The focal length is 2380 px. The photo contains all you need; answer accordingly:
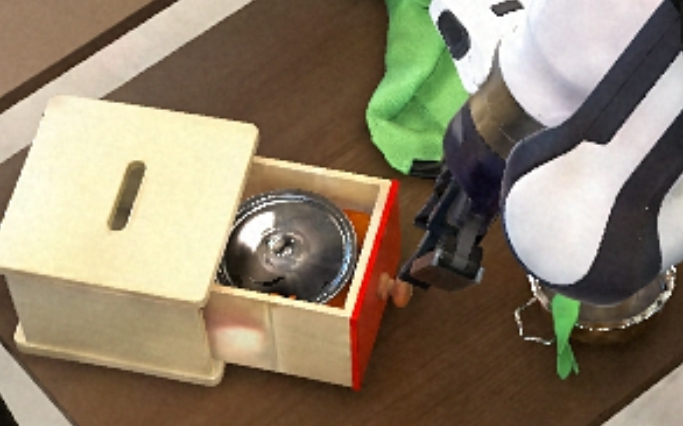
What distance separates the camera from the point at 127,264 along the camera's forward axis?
5.091 feet

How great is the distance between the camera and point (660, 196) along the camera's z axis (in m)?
1.208

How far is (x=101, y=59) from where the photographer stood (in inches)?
107.42

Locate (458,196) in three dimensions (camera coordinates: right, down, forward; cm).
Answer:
(7.2, -1.0, 147.2)

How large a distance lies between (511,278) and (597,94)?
1.534ft

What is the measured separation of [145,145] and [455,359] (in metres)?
0.257

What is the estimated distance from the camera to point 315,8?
1820 mm

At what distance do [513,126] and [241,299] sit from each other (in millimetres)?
267

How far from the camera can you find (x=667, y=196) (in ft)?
3.994

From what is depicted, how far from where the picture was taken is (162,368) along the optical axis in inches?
63.82

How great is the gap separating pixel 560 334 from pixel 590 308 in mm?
69

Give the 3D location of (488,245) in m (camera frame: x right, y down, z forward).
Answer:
(0.103, 0.023, 1.677)

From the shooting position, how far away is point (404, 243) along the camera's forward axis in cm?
168.4

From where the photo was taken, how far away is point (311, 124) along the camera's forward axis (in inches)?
69.04
